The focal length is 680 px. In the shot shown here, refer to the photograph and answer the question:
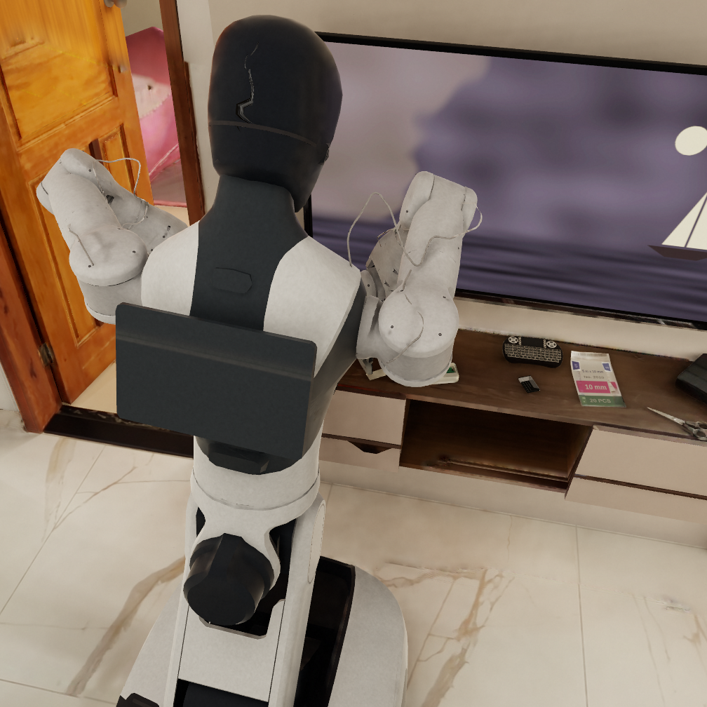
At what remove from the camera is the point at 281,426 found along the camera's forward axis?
898 millimetres

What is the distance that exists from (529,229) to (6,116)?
5.110 feet

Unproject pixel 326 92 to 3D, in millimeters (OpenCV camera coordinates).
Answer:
(-35, -335, 870)

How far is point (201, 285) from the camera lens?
90.5 centimetres

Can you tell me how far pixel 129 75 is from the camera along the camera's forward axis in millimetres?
2467

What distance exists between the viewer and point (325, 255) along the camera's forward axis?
0.938 metres

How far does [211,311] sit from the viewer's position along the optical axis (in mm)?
907

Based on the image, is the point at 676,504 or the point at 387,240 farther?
the point at 676,504

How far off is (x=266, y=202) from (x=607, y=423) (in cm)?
102.2

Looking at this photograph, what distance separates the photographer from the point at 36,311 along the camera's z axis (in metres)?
2.342

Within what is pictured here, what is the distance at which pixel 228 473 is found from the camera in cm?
111.5

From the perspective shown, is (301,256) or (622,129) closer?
(301,256)

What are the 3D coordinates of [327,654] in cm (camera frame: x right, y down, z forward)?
(-6.7, 78.3, 176.9)

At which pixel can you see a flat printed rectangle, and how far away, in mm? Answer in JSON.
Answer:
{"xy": [596, 388], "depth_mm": 1621}

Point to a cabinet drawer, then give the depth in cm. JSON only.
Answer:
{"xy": [670, 480], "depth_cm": 159.1}

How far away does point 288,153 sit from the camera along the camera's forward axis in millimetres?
847

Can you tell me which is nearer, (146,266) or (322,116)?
(322,116)

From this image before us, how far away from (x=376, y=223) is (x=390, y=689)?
1033mm

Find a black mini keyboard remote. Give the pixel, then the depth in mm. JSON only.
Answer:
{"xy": [520, 353], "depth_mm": 1683}

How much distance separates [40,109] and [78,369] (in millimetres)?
974
